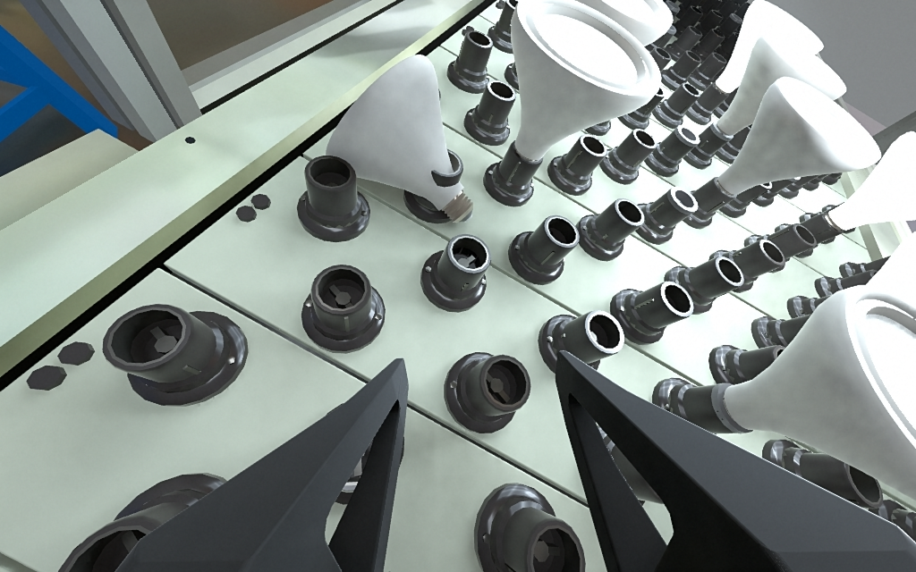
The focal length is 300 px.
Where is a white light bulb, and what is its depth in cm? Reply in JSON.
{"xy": [796, 127], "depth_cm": 28.5}
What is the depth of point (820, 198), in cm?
57.5
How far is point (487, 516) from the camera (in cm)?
19.7
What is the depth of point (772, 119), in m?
0.30
